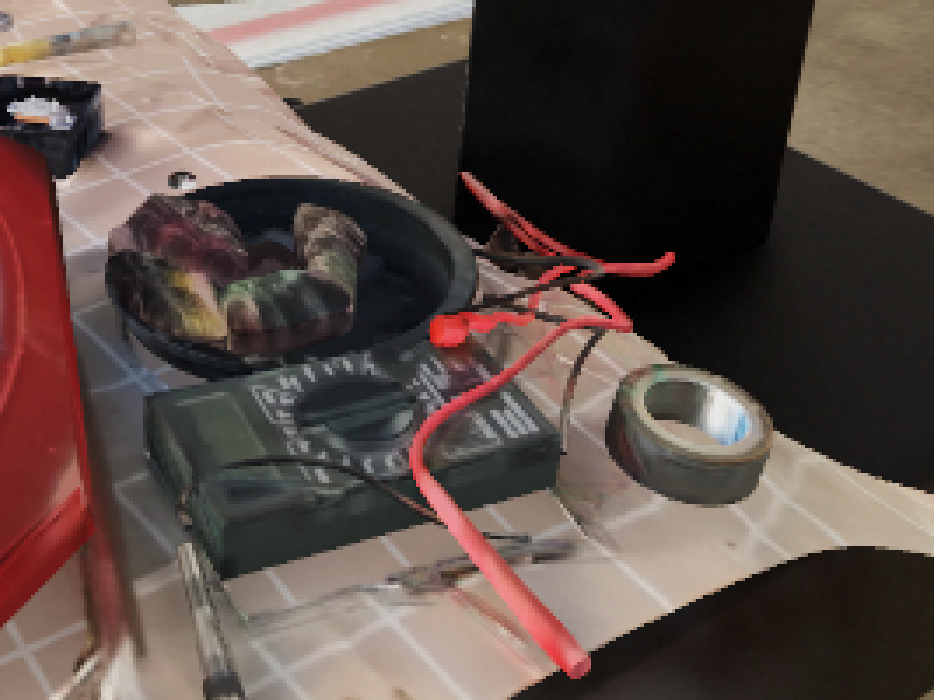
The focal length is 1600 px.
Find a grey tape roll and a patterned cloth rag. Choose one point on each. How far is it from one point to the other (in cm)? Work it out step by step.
Grey tape roll: at (645, 404), depth ≈ 59.1 cm
Patterned cloth rag: at (208, 278), depth ≈ 62.3 cm
Offset across the image ≈ 16.9 cm
Depth offset = 62.3 − 59.1 = 3.2 cm
Straight-line distance = √(offset across the image² + depth offset²) = √(16.9² + 3.2²) = 17.2 cm
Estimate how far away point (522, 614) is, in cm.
48.5
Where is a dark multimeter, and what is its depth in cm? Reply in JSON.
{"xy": [372, 439], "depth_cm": 53.5}
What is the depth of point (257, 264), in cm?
62.8
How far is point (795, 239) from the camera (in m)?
1.132
